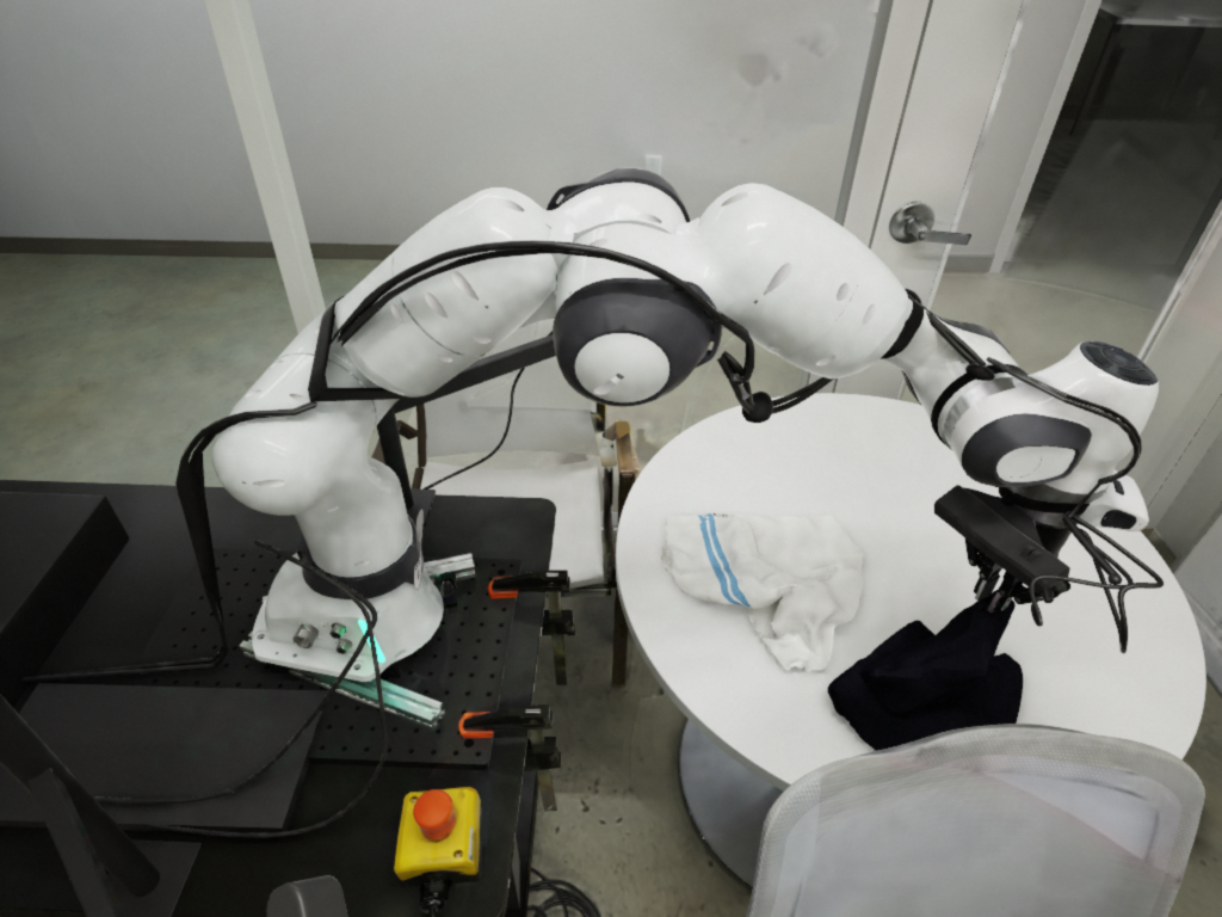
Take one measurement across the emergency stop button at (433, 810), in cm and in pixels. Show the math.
Physical size ≈ 4.9 cm
Edge pixels: (424, 792), (447, 836)
Size in the image = √((447 - 424)² + (836 - 792)²) = 50 px
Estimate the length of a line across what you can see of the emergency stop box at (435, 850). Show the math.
Physical size ≈ 8.7 cm
Edge pixels: (396, 850), (481, 850)
Size in the image = 481 - 396 = 85 px
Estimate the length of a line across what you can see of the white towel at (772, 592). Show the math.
Physical size ≈ 27.5 cm
Edge pixels: (682, 591), (861, 593)
Size in the image = √((861 - 682)² + (593 - 591)²) = 179 px
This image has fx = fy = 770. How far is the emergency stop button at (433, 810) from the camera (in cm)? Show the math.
Distance = focal length · physical size / size in the image = 770 · 4.9 / 50 = 75.5 cm
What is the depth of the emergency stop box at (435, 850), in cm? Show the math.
Distance = focal length · physical size / size in the image = 770 · 8.7 / 85 = 78.8 cm
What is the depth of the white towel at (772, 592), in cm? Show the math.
Distance = focal length · physical size / size in the image = 770 · 27.5 / 179 = 118.3 cm
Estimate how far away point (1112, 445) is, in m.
0.706
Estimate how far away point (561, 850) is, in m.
1.587
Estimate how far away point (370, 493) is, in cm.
76.0
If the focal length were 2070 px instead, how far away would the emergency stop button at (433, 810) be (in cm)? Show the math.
Distance = focal length · physical size / size in the image = 2070 · 4.9 / 50 = 202.9 cm
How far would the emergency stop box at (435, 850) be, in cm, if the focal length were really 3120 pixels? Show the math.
Distance = focal length · physical size / size in the image = 3120 · 8.7 / 85 = 319.3 cm
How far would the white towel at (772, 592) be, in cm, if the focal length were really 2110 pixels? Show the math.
Distance = focal length · physical size / size in the image = 2110 · 27.5 / 179 = 324.2 cm
